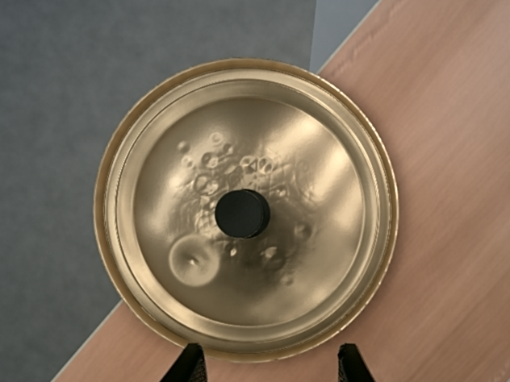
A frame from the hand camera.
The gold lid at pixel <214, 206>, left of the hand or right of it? Left.
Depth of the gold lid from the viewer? Roughly 18.9 cm.
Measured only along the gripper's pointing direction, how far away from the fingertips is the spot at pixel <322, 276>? Roughly 7.0 cm.
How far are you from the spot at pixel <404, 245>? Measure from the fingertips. Roughly 10.9 cm.
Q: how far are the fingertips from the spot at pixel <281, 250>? Roughly 7.2 cm.
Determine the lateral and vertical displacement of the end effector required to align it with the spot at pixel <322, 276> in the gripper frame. 2.4 cm to the right, 1.1 cm down.
